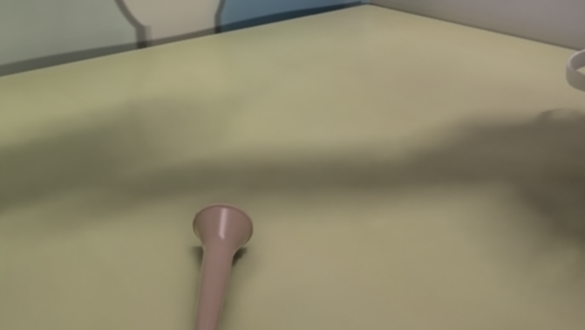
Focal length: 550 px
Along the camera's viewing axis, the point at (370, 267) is 8.1 inches out.
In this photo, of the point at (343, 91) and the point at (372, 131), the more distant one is the point at (343, 91).
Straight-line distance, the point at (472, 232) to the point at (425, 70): 8.1 inches.
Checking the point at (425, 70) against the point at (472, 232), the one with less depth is the point at (472, 232).
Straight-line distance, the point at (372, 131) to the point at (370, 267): 4.8 inches.
